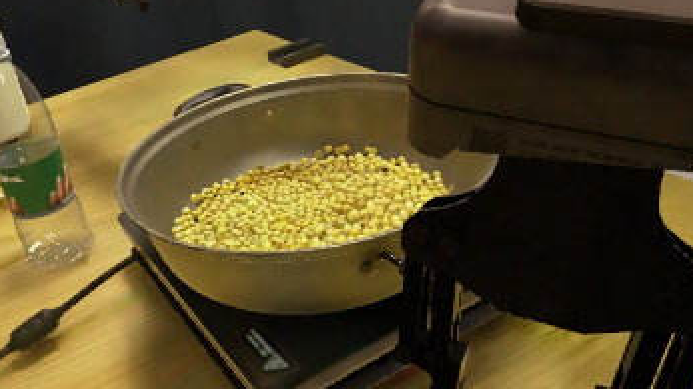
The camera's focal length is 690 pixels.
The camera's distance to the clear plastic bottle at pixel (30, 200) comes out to 591mm.
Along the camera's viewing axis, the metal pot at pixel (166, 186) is 555mm out.
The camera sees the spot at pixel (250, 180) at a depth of 611mm.
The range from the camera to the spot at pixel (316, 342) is 443mm.
